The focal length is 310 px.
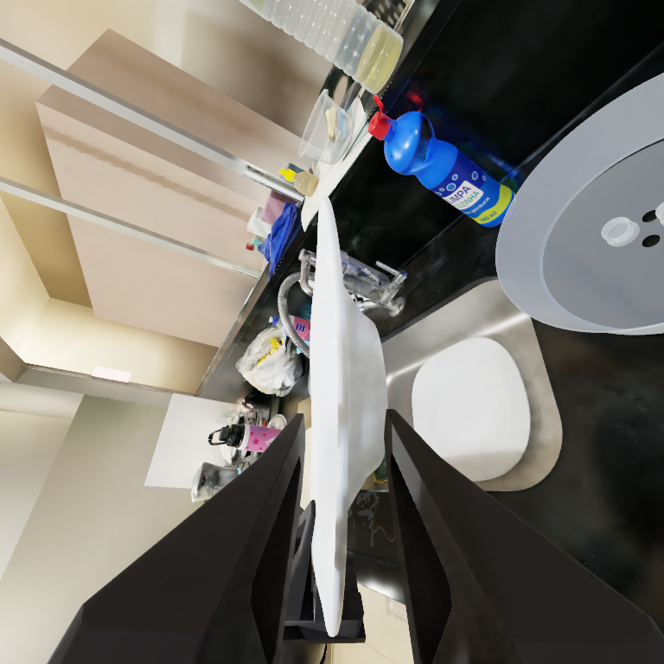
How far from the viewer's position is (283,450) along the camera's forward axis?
0.084 metres

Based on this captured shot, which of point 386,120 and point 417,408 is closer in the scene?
point 386,120

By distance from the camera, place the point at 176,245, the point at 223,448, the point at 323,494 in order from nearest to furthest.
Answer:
the point at 323,494 → the point at 176,245 → the point at 223,448

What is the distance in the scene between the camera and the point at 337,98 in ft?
3.496

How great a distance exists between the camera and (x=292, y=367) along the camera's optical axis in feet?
3.577

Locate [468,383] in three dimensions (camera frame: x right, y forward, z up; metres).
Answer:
(0.292, 0.659, -0.110)

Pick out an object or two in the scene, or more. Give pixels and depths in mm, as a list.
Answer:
- blue cleaner bottle [429, 158]: 429 mm
- white plate [341, 456]: 93 mm
- clear plastic tub [324, 136]: 483 mm

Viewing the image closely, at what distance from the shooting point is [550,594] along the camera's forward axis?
0.040 m

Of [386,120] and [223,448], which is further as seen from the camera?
[223,448]

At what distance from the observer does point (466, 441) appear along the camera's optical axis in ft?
2.047

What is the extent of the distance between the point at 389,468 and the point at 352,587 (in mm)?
263

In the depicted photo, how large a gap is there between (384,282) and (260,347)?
0.694 meters

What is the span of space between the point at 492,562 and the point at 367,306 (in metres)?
0.682

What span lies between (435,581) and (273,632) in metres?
0.043

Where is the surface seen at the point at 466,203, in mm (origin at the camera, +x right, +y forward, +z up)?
(210, 480, 200)

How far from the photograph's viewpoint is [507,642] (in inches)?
1.39

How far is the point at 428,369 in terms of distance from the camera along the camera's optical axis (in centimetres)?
75.2

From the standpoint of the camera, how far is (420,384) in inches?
29.99
